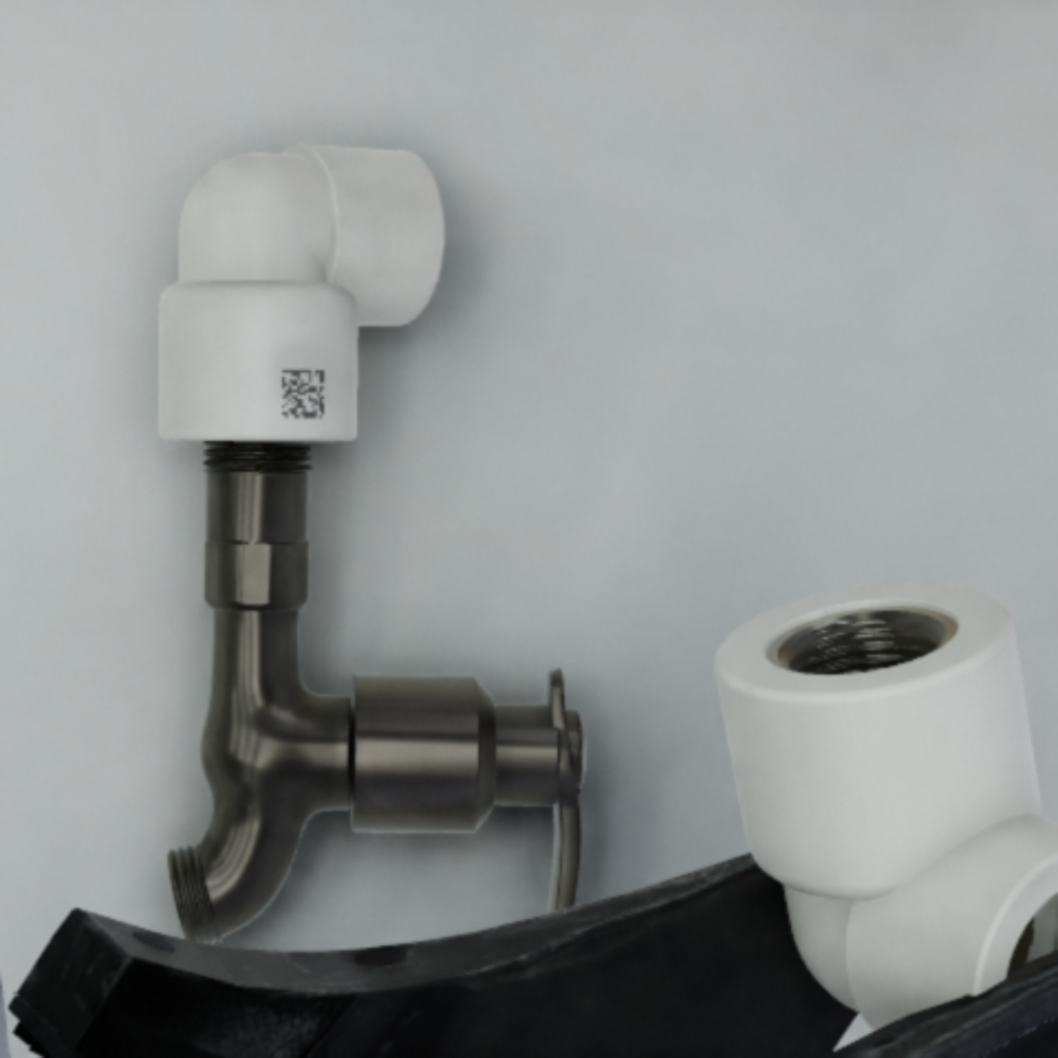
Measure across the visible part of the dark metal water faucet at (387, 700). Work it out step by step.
Real span ≈ 6.8 cm
Endpoints: (209, 690), (577, 712)
Apparent span = √((577 - 209)² + (712 - 690)²) = 369 px
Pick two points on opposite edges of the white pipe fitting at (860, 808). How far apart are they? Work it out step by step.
Real span ≈ 3.6 cm
Endpoints: (745, 834), (1035, 771)
Apparent span = √((1035 - 745)² + (834 - 771)²) = 297 px
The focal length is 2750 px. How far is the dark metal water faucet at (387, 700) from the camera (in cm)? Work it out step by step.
Distance = focal length · real span / apparent span = 2750 · 6.8 / 369 = 50.7 cm
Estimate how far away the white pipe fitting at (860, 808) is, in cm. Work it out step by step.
Distance = focal length · real span / apparent span = 2750 · 3.6 / 297 = 33.3 cm
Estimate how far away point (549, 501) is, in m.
0.540
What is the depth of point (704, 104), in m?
0.548
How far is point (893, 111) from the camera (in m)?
0.550
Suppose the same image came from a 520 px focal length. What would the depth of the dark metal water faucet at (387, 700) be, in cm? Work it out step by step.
Distance = focal length · real span / apparent span = 520 · 6.8 / 369 = 9.6 cm
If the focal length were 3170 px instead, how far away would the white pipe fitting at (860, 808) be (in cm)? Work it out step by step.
Distance = focal length · real span / apparent span = 3170 · 3.6 / 297 = 38.4 cm
